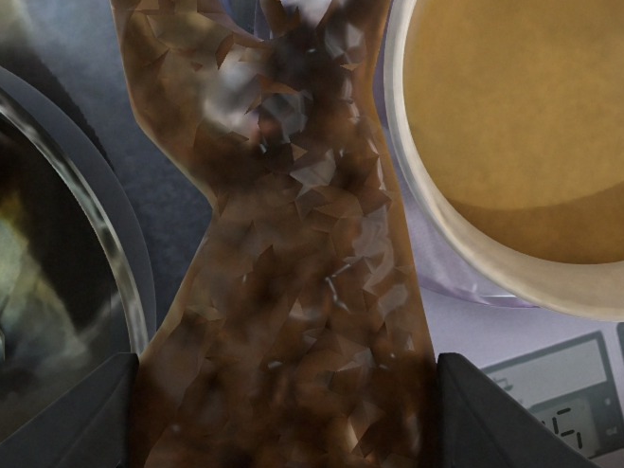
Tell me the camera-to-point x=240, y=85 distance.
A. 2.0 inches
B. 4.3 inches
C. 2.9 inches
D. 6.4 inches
B

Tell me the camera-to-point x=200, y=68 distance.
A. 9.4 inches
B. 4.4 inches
B

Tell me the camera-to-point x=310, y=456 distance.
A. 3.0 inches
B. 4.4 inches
B

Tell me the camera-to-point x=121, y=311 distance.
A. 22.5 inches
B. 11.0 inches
B

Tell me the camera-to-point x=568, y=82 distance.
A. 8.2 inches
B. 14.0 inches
A

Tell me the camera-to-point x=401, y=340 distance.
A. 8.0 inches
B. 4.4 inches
B

